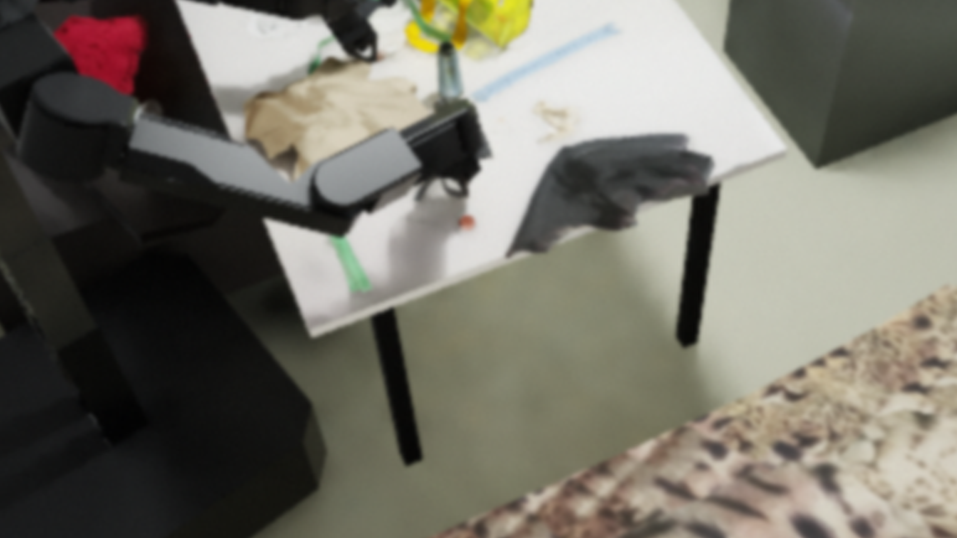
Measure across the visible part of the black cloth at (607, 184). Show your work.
Real span ≈ 33.9 cm
Endpoints: (528, 208), (706, 154)
Span in pixels = √((706 - 528)² + (208 - 154)²) = 186 px
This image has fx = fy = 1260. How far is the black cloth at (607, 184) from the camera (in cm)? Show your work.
Distance from the camera = focal length × real span / span in pixels = 1260 × 33.9 / 186 = 229.6 cm
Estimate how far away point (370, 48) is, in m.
2.39
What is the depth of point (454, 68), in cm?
234.3
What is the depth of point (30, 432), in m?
2.46
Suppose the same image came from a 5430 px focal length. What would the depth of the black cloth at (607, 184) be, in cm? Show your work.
Distance from the camera = focal length × real span / span in pixels = 5430 × 33.9 / 186 = 989.7 cm
